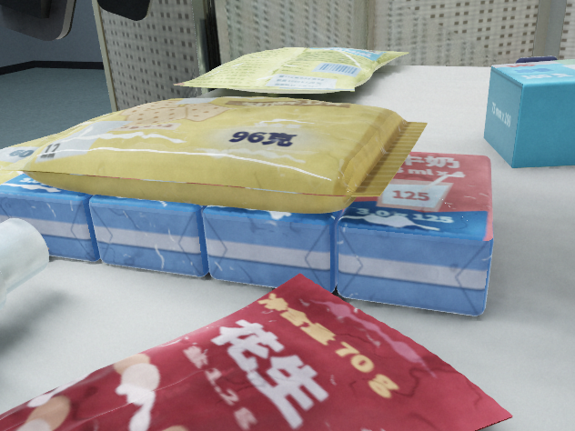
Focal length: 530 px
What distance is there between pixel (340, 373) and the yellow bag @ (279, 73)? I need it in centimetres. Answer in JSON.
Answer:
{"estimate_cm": 38.9}
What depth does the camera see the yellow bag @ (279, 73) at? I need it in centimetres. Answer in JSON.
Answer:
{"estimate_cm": 47.7}
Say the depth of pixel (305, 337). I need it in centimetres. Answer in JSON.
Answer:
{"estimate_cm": 14.0}
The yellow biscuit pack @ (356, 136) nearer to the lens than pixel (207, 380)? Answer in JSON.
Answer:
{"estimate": false}
